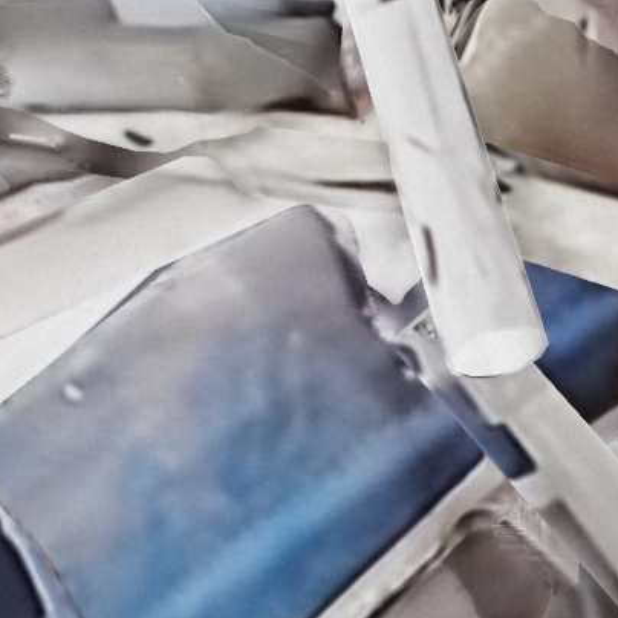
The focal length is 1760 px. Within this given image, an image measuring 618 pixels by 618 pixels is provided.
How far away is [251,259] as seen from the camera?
65.6 cm

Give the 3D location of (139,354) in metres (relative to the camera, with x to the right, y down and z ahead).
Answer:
(-0.059, 0.016, 0.609)

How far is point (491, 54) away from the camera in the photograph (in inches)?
24.62

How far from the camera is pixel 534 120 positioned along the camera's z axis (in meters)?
0.65

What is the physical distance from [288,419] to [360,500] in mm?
39

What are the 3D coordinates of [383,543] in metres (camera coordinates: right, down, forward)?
(0.026, 0.083, 0.628)

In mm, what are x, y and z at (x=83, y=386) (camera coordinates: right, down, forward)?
(-77, 26, 595)

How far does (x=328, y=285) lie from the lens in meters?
0.64

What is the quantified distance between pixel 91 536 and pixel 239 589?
0.06 m

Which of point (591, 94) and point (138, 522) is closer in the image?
point (138, 522)

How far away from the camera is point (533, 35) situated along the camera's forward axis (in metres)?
0.66

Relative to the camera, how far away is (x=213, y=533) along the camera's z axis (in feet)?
1.90

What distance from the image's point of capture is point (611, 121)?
0.68 metres

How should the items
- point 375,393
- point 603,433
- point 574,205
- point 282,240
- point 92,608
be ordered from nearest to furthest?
point 574,205, point 92,608, point 375,393, point 282,240, point 603,433

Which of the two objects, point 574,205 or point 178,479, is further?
point 178,479

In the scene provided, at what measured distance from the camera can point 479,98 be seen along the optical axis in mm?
620

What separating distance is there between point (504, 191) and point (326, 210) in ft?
0.58

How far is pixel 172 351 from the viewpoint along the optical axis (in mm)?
610

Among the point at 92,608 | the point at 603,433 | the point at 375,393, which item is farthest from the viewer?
the point at 603,433

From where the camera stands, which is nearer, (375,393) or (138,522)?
(138,522)

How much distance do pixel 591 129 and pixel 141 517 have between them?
232 mm

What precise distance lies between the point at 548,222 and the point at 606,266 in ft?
0.07

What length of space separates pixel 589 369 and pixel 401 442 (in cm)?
9.8
